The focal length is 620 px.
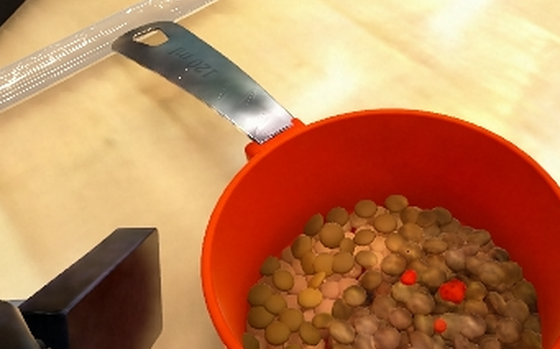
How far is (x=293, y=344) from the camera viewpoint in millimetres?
138

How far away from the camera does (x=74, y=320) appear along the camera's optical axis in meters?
0.090

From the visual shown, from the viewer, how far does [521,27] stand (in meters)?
0.218

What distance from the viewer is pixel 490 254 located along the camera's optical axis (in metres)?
0.147

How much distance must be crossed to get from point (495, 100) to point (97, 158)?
0.125 meters

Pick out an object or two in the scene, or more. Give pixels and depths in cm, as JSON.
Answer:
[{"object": "clear plastic tube", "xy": [56, 56], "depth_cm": 21.3}, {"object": "red measuring cup", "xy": [470, 184], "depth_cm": 14.6}]

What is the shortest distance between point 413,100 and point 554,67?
53 mm

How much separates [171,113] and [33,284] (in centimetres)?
6.6

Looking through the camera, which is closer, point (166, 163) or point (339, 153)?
point (339, 153)

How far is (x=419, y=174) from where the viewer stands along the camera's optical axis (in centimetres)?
15.3

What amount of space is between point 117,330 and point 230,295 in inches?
1.29

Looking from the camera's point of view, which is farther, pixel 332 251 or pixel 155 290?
pixel 332 251

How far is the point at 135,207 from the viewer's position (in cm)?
18.0

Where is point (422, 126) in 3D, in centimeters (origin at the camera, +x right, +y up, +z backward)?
(3.4, 1.1, -14.2)

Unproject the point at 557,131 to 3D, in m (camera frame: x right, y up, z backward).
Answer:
(0.085, 0.013, -0.180)

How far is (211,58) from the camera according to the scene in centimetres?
16.7

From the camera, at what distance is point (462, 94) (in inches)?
7.73
